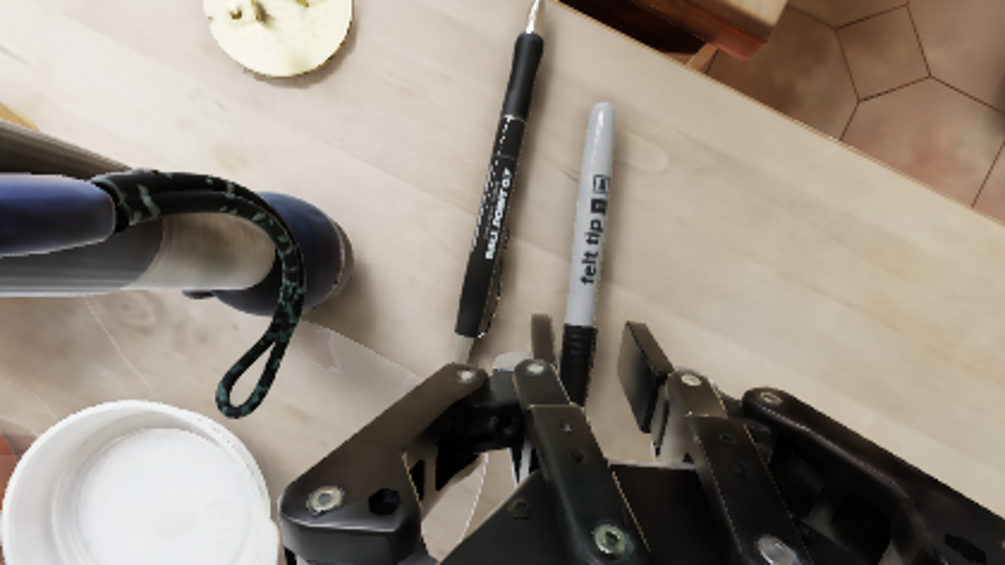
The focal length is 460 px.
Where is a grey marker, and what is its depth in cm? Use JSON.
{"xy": [601, 123], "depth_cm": 17.3}
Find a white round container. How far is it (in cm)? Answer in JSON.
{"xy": [128, 559], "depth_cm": 18.0}
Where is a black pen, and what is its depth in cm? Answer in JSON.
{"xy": [472, 310], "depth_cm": 17.3}
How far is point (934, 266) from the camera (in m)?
0.186
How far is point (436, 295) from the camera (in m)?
0.184
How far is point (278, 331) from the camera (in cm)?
12.7
